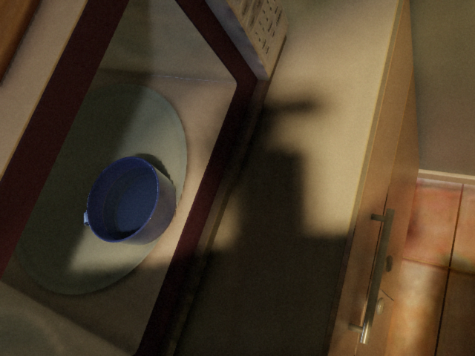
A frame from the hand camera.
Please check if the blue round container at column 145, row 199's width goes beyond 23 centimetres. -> nope
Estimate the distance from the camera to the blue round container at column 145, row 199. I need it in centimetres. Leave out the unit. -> 50.1
